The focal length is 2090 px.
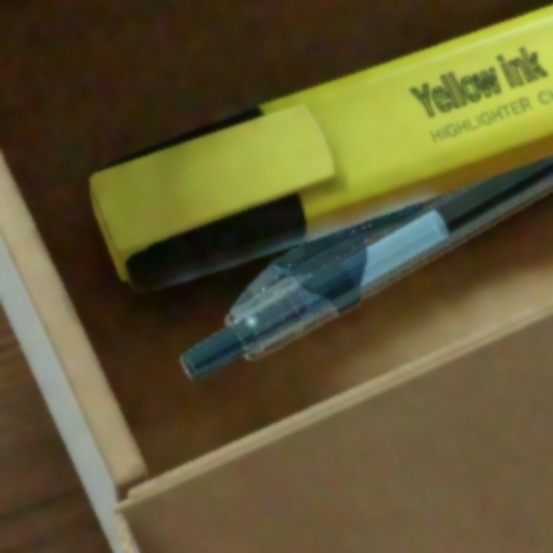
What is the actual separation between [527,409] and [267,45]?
13.9cm

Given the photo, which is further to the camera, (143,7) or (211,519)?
(143,7)

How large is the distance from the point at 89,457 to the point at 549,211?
0.127 metres

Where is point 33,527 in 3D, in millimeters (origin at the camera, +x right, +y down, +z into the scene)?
(-43, 45, 371)

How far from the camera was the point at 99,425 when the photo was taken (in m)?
0.274

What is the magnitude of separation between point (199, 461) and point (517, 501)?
0.153 feet

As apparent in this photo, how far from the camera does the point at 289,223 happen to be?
0.364m

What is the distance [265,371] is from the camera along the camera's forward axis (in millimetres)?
380

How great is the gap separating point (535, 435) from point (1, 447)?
124 mm

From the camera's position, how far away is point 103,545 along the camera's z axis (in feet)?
1.214

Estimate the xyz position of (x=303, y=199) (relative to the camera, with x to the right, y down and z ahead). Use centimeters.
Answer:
(0.5, -1.3, 36.4)

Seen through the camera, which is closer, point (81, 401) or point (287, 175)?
point (81, 401)

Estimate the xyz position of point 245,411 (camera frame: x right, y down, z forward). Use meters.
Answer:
(-0.006, 0.024, 0.377)

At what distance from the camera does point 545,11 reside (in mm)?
380

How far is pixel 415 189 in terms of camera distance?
36.9 centimetres

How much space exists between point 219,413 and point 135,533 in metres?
0.105

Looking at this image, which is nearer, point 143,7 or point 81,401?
point 81,401

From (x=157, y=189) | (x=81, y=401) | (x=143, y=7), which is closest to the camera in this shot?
(x=81, y=401)

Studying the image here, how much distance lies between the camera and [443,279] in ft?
1.267

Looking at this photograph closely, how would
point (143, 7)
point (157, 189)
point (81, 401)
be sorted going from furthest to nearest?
1. point (143, 7)
2. point (157, 189)
3. point (81, 401)

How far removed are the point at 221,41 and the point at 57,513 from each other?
0.320ft

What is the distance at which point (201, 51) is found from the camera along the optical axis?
0.403m

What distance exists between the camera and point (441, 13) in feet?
1.332
